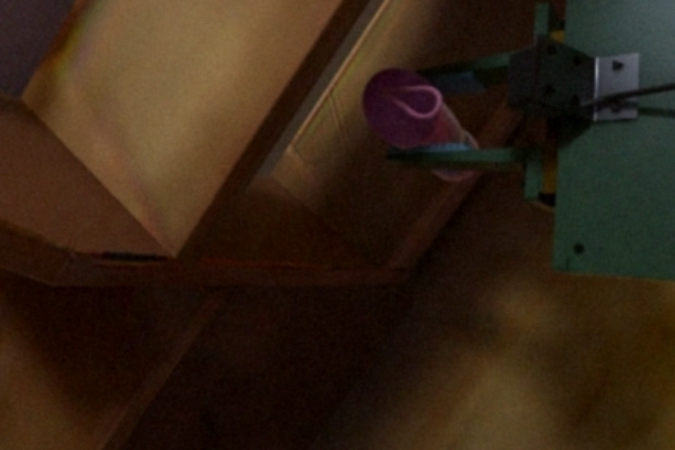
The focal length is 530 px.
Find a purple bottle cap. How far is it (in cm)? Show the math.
Location: (396, 93)
Edge pixels: (372, 77), (427, 132)
Size in pixels = √((427 - 372)² + (132 - 77)²) = 78 px
Real size ≈ 3.8 cm
Depth = focal length · real size / size in pixels = 530 · 3.8 / 78 = 25.8 cm
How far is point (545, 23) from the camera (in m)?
0.243
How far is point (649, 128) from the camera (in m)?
0.212
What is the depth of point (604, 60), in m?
0.223
